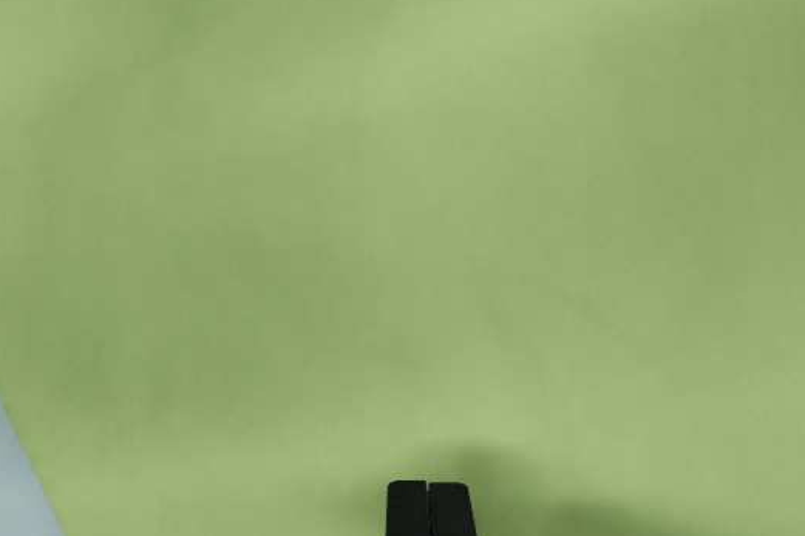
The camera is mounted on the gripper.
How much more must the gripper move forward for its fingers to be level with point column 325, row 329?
approximately 34 mm
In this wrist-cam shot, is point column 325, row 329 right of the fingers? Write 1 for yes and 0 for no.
0
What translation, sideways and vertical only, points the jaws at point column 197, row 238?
left: 50 mm; up: 33 mm
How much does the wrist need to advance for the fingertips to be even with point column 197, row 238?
approximately 51 mm
